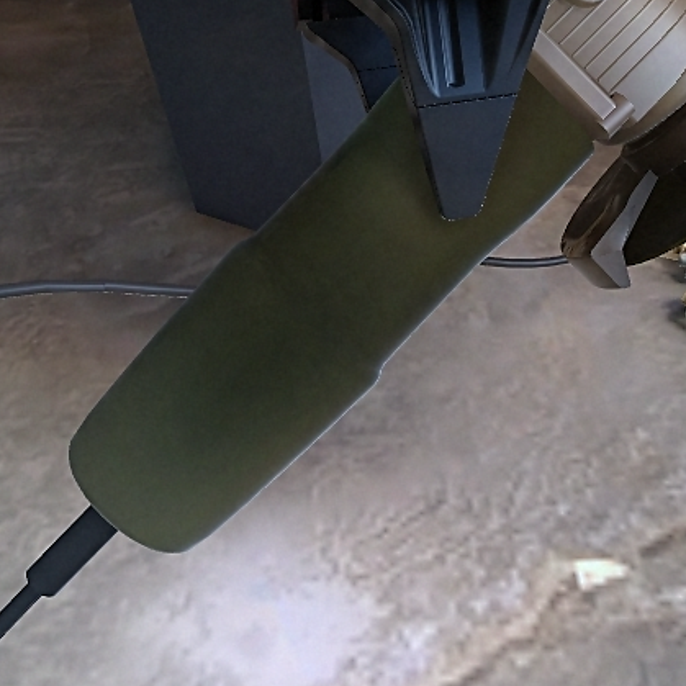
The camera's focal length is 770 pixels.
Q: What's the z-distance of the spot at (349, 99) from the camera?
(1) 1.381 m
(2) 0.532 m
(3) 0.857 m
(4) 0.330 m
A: 2
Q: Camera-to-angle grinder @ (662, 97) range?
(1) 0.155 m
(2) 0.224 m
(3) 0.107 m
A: 2
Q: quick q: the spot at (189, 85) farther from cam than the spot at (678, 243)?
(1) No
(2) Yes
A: 2
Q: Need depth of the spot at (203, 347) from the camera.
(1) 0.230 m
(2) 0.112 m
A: 1
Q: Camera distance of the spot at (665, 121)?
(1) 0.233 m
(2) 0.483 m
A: 1
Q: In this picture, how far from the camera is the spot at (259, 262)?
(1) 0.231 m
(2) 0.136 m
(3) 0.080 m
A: 1
